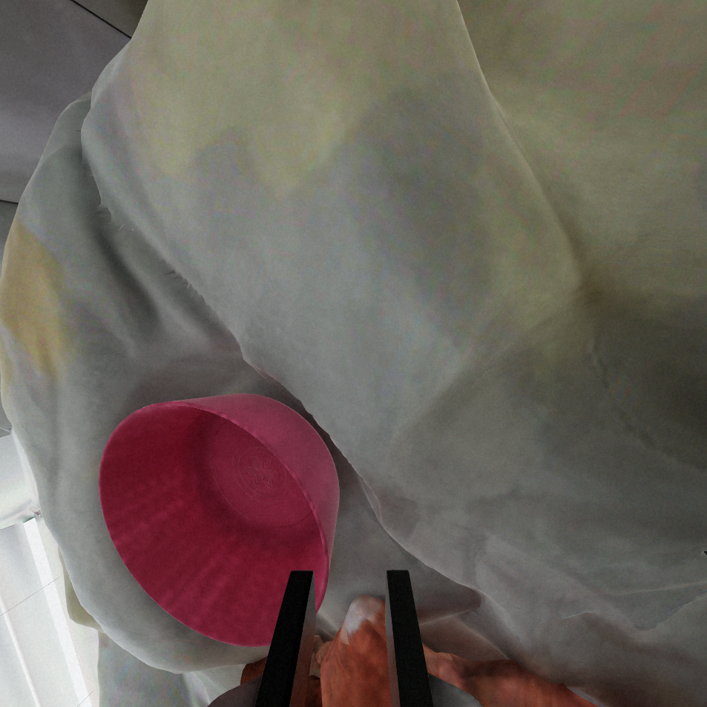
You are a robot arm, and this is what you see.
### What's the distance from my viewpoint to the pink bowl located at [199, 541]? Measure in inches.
6.5

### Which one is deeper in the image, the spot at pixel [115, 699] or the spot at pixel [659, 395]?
spot at pixel [115, 699]

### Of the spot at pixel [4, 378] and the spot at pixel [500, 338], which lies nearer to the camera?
spot at pixel [500, 338]

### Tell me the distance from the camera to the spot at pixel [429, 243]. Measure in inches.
2.7

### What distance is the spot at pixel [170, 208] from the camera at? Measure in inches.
5.0

